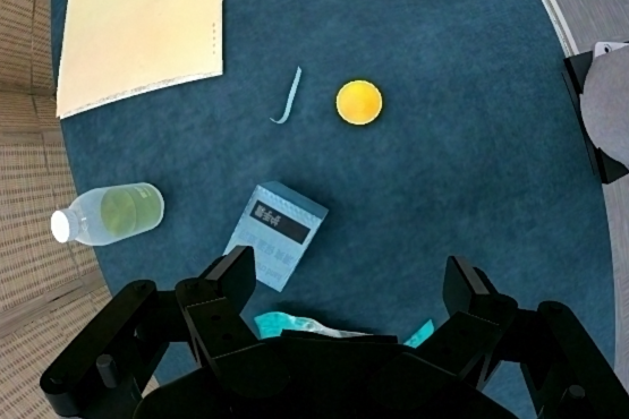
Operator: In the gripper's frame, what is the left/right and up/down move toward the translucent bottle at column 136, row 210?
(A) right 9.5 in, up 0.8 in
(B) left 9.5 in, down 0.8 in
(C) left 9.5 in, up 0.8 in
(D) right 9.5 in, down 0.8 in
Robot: B
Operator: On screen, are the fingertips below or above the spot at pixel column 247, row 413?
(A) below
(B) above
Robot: B
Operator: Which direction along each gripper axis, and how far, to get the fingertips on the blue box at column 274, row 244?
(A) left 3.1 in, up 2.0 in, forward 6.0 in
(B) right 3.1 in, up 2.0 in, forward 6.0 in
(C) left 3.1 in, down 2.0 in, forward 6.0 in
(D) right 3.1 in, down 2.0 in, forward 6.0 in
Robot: C
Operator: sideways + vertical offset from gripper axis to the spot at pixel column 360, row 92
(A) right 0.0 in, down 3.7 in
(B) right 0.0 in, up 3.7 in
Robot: B
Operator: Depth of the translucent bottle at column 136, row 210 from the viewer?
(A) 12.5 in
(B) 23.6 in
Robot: A
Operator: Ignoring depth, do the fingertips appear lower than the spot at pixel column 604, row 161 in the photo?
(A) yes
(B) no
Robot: A
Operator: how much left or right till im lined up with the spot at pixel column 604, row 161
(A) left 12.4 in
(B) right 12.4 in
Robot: B
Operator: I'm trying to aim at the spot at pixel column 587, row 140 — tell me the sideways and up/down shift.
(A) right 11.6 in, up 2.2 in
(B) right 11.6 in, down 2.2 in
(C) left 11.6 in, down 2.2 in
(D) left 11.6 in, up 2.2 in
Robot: A
